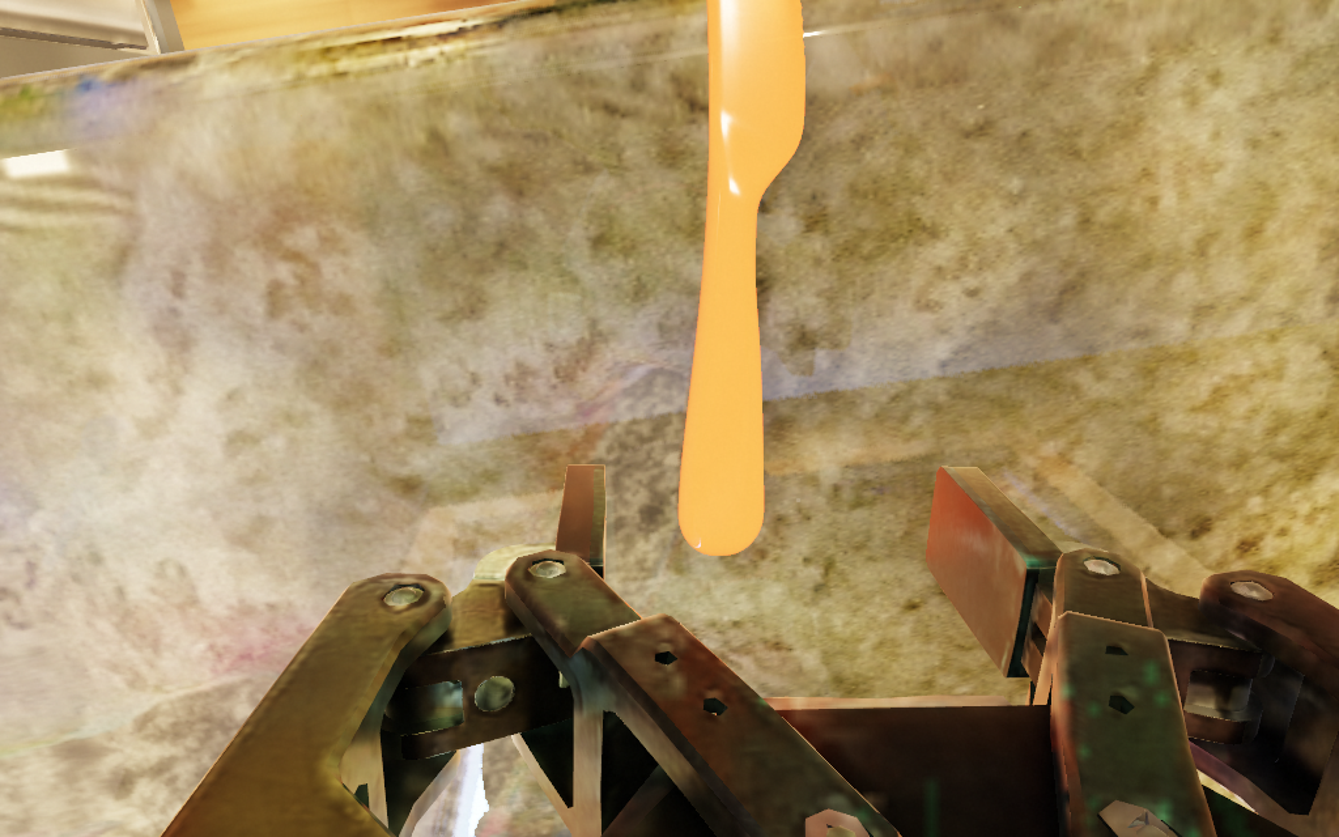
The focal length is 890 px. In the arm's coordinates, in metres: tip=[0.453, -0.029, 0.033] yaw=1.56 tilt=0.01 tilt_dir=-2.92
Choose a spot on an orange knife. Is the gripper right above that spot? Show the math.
Orange knife: at (765, 51)
Spot straight below the gripper: (727, 414)
Offset right in the picture ≈ 0.004 m
Offset up in the picture ≈ 0.084 m
Picture right, in the arm's axes = (cos(yaw), sin(yaw)) = (cos(1.56), sin(1.56)) = (0.011, 1.000)
Picture up, in the arm's axes = (-sin(yaw), cos(yaw)) = (-1.000, 0.011)
Move = offset right × picture right + offset up × picture up = 0.004 × (0.011, 1.000) + 0.084 × (-1.000, 0.011) = (-0.084, 0.005) m
Target = tip + move = (0.453, -0.029) + (-0.084, 0.005) = (0.369, -0.024) m
Distance to move = √((-0.084)² + 0.005²) = 0.084 m
Lined up (within 0.02 m)? 0.084 ≥ 0.02, so no
